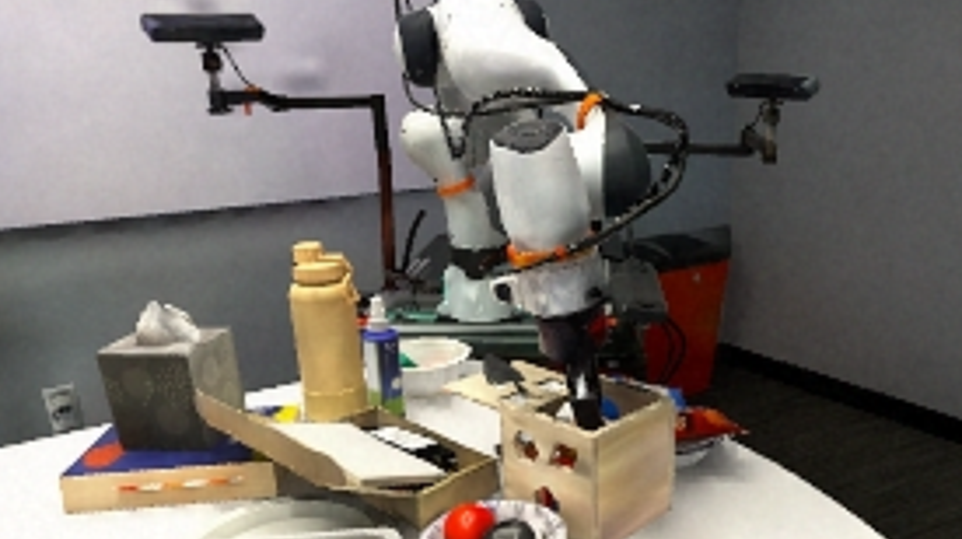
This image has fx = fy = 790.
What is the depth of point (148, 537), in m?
0.88
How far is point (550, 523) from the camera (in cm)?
83.7
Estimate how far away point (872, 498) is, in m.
2.49
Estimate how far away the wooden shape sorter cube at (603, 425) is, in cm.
89.5
